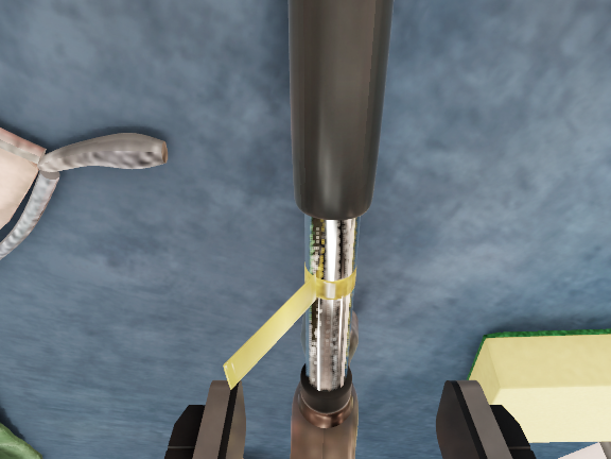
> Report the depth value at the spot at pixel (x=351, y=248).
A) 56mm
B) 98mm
B)
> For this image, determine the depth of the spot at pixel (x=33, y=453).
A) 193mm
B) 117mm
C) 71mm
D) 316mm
D)
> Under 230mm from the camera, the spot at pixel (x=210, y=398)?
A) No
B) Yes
B)
